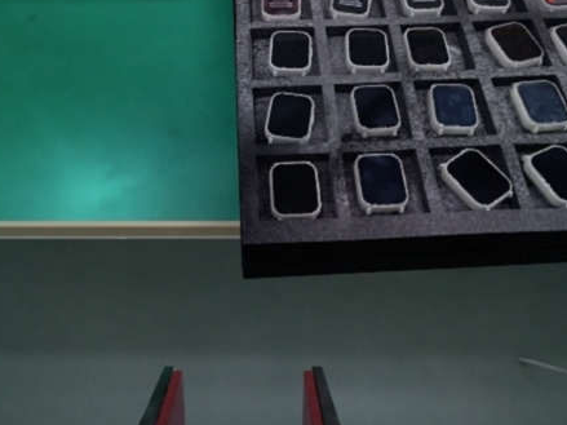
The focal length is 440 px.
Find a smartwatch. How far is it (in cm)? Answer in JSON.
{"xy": [422, 48], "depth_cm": 40.6}
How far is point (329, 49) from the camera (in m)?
0.423
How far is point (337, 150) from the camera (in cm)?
35.8
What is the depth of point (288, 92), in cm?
39.5
